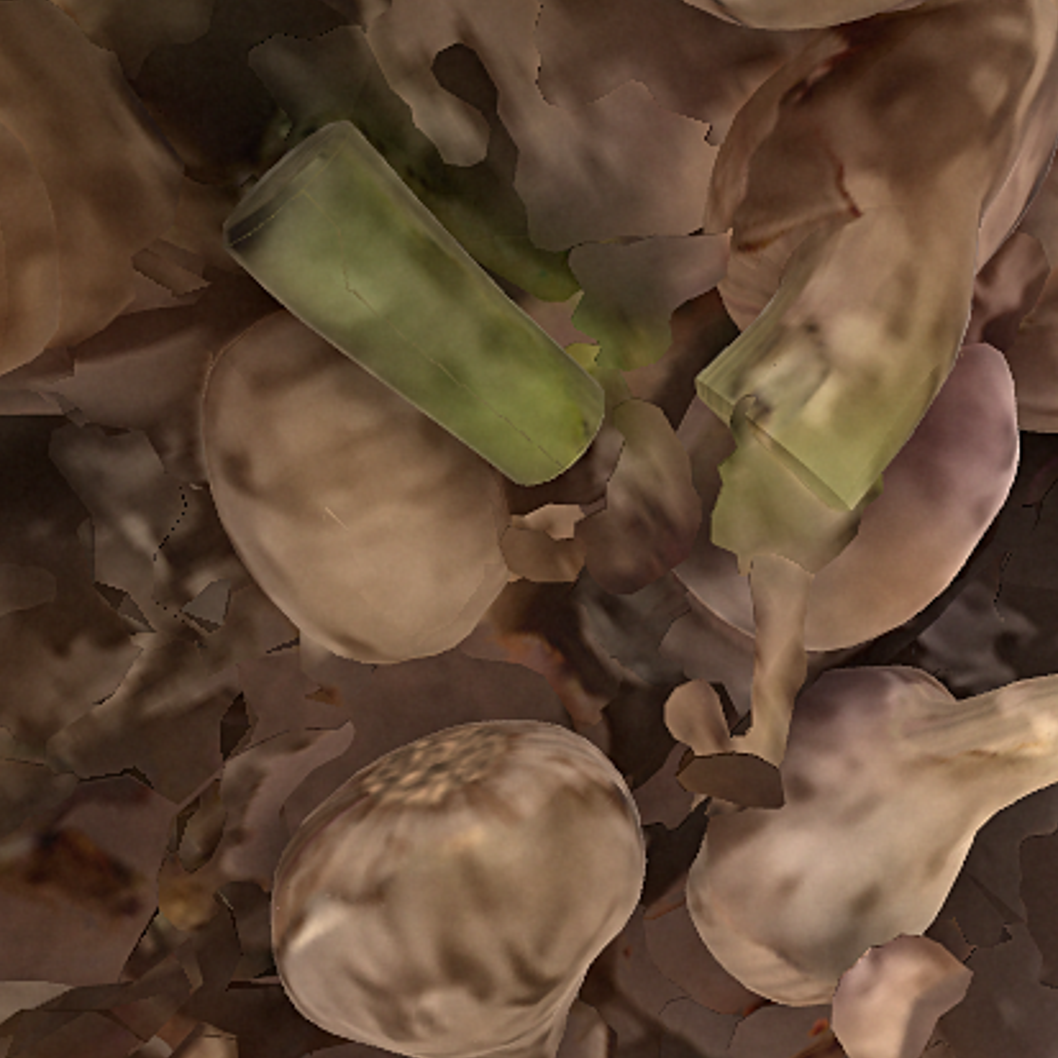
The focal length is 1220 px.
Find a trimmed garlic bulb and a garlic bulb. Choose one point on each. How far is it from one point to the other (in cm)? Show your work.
Trimmed garlic bulb: pixel (892, 787), depth ≈ 16.9 cm
Garlic bulb: pixel (388, 877), depth ≈ 14.8 cm
Difference across the image ≈ 6.7 cm
Depth difference = 16.9 - 14.8 = 2.1 cm
Total distance = √(difference across the image² + depth difference²) = √(6.7² + 2.1²) = 7.0 cm
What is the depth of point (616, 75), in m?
0.135
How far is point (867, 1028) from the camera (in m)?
0.155
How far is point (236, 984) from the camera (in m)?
0.178
